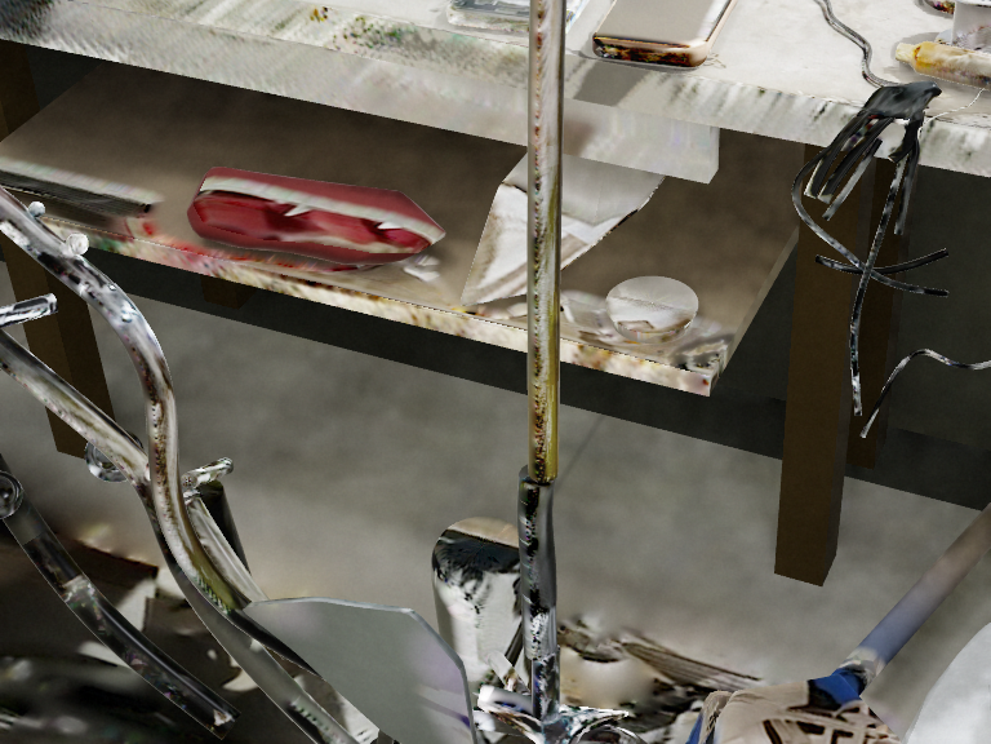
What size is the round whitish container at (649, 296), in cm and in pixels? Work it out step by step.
Real size ≈ 6.1 cm
Edges: (606, 310), (698, 310)
Apparent size = 698 - 606 = 92 px
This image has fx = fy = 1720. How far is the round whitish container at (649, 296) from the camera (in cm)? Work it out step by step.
Distance = focal length × real size / apparent size = 1720 × 6.1 / 92 = 114.0 cm
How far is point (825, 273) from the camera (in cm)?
126.3
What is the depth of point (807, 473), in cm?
138.5
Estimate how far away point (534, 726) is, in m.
1.219
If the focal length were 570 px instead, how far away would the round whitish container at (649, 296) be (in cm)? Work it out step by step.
Distance = focal length × real size / apparent size = 570 × 6.1 / 92 = 37.8 cm
